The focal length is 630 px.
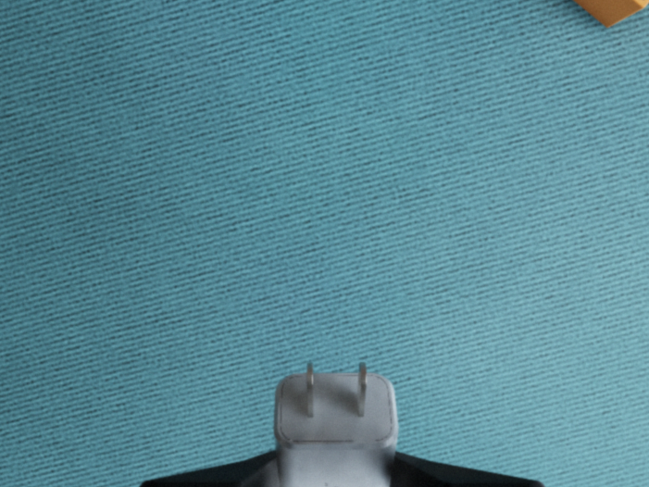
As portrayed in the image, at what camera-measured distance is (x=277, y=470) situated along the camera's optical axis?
16.8cm

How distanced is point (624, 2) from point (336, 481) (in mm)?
186

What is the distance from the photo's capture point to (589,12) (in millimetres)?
243

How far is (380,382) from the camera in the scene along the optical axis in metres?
0.167

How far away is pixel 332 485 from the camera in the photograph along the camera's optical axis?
0.545 feet

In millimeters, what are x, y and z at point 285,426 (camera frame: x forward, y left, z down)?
(157, 10, 45)

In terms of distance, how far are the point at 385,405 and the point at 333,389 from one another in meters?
0.014

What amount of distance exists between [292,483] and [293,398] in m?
0.023

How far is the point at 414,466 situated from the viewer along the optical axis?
143 millimetres

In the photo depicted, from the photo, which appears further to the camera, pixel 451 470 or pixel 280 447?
pixel 280 447

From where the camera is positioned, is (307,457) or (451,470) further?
(307,457)

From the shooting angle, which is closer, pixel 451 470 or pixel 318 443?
pixel 451 470

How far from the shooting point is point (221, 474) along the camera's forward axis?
0.126 m

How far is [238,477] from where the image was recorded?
0.400ft

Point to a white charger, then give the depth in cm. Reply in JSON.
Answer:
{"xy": [331, 441], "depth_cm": 15.4}

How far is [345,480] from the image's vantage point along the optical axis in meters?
0.164

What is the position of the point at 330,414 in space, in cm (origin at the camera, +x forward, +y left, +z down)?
(16.0, -0.2, 4.3)
